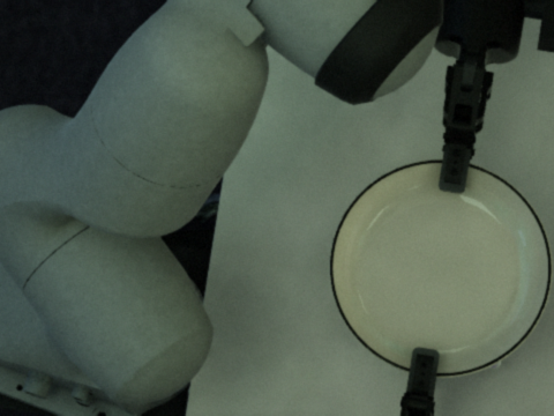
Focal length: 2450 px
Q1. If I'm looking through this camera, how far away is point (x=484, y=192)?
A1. Approx. 2.04 m.

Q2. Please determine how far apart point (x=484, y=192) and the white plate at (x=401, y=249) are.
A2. Approx. 0.08 m.

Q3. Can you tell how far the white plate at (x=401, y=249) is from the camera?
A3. Approx. 2.04 m.

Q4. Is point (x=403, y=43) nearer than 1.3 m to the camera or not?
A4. No.

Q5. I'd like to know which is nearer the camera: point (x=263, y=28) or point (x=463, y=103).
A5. Point (x=263, y=28).

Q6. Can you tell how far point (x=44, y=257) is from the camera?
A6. Approx. 1.83 m.

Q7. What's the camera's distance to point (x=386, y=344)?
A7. Approx. 2.02 m.

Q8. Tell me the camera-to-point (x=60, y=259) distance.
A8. Approx. 1.82 m.

